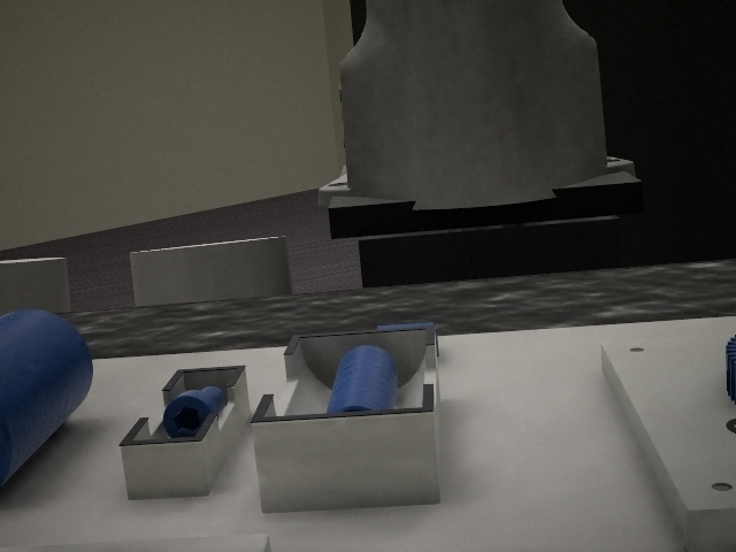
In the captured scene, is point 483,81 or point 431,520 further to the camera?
point 483,81

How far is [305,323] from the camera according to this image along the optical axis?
40.9 centimetres

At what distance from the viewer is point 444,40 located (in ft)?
1.884

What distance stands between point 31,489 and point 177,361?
0.100 meters

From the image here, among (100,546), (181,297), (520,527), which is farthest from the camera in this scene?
(181,297)

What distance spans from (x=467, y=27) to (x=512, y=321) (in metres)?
0.237

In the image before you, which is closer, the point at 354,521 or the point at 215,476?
the point at 354,521

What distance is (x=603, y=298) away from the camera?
1.334 feet

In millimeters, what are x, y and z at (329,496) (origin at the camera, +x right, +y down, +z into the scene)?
(-8, 46, 228)

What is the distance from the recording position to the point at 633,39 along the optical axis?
1.842m

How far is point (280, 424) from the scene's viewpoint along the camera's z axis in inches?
8.87

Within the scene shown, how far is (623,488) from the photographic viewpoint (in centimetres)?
22.6

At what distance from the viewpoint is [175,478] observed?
0.241m

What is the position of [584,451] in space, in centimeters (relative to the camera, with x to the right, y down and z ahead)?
(5.0, 4.0, 24.8)

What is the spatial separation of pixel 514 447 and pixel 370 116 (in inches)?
14.91

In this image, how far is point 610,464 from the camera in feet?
0.785

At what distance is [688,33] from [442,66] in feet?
4.365

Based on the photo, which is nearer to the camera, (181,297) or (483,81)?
(483,81)

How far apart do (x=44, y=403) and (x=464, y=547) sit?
0.113 m

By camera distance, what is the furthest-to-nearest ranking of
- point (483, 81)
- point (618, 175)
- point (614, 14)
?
point (614, 14), point (618, 175), point (483, 81)

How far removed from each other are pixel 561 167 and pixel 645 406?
1.176 feet

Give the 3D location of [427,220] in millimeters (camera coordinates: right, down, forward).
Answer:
(32, -30, 589)

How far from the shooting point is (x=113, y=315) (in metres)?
0.451
